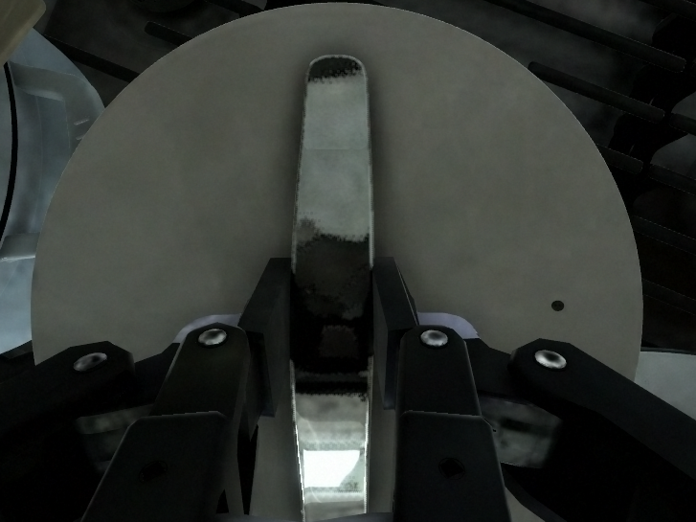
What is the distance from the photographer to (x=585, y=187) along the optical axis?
136 millimetres

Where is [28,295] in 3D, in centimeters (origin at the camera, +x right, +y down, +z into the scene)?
(-15.9, 1.7, 21.0)

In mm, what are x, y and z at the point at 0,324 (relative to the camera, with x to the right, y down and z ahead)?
(-170, 31, 207)

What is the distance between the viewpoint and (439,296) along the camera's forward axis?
13.5cm

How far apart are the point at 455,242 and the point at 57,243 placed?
13.0 centimetres

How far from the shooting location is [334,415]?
11.1 cm

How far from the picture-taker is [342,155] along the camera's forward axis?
0.121 metres

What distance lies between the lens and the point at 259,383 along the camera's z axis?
0.086 meters

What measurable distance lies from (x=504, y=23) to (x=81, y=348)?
1.210 feet

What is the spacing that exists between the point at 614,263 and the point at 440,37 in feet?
0.308

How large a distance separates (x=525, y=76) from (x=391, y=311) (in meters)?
0.101

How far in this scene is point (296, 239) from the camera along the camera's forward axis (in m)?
0.109

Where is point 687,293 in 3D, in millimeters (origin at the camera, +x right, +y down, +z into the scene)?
(263, 25, 319)

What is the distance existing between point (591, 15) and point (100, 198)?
365 mm

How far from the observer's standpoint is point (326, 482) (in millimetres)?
124

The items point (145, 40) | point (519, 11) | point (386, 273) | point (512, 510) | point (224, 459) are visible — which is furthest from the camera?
point (145, 40)

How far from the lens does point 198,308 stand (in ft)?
0.447

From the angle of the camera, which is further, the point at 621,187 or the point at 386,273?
the point at 621,187

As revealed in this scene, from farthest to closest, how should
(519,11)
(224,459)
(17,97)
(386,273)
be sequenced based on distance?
(519,11) > (17,97) > (386,273) > (224,459)

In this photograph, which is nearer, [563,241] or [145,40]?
[563,241]

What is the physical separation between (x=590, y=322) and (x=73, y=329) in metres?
0.168

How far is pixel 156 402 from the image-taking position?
0.061 meters
